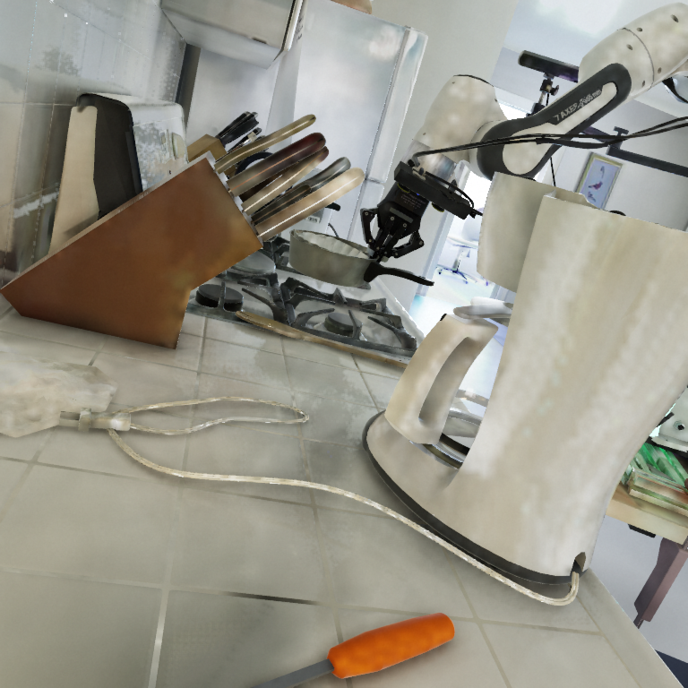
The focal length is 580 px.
camera to the wooden knife block located at (191,237) distance pls
Options: 299.4 centimetres | 140.9 centimetres | 66.3 centimetres
66.3 centimetres

distance camera the kitchen appliance located at (629,329)
Options: 21.4 centimetres | 40.1 centimetres
40.1 centimetres

Depth estimate for the spatula located at (367,651), please.
Options: 16.8 centimetres | 34.6 centimetres
34.6 centimetres

How much distance separates the camera from the wooden spoon located at (258,318)?
Options: 43.5 centimetres | 91.0 centimetres
91.0 centimetres

Depth difference? the silver pot located at (327,270) vs. the spot at pixel (491,311).
Options: 46.8 centimetres | 76.7 centimetres
46.8 centimetres

Estimate depth: the spot at pixel (318,371).
Options: 148.7 centimetres | 78.6 centimetres
78.6 centimetres

Find the depth of the burner grate located at (393,320).
Options: 109.2 centimetres | 57.8 centimetres
109.2 centimetres

Range to the spot at pixel (336,398)?
Options: 72.1 centimetres | 36.6 centimetres
72.1 centimetres

